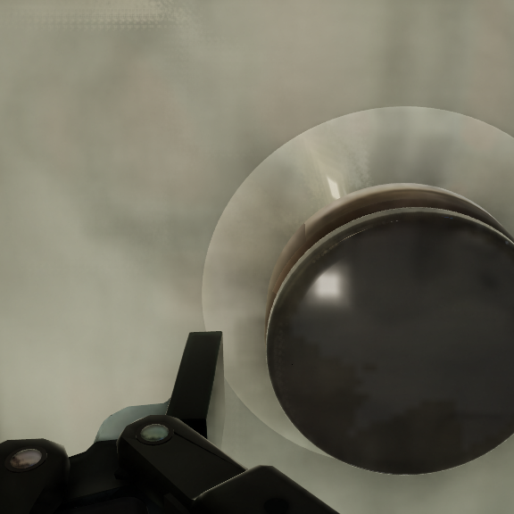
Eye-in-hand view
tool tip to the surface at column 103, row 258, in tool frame 3.0 in to the left, 0.5 in up, 1.0 in forward
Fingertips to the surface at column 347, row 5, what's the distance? around 3.2 in
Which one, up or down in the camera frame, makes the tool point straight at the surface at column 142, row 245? up
